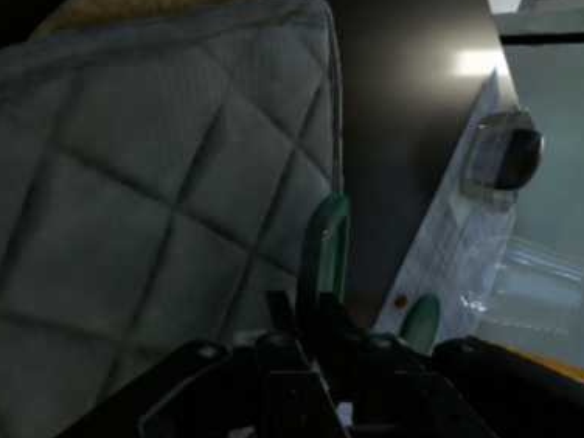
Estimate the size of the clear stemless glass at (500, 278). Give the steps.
Physical size ≈ 12.5 cm
Edge pixels: (458, 264), (580, 305)
Size in pixels = √((580 − 458)² + (305 − 264)²) = 129 px
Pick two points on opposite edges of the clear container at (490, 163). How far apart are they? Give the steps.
Physical size ≈ 8.7 cm
Edge pixels: (481, 207), (511, 105)
Size in pixels = √((511 − 481)² + (207 − 105)²) = 106 px
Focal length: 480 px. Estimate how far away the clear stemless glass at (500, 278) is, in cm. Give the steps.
Distance from the camera = focal length × physical size / size in pixels = 480 × 12.5 / 129 = 46.5 cm
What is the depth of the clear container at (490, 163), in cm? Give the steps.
Distance from the camera = focal length × physical size / size in pixels = 480 × 8.7 / 106 = 39.4 cm
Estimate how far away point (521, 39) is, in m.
0.784
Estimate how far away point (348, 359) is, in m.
0.136
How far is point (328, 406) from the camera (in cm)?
9.0
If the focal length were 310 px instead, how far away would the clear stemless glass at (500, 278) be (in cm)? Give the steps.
Distance from the camera = focal length × physical size / size in pixels = 310 × 12.5 / 129 = 30.0 cm
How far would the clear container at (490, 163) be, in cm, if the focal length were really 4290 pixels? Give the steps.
Distance from the camera = focal length × physical size / size in pixels = 4290 × 8.7 / 106 = 352.1 cm
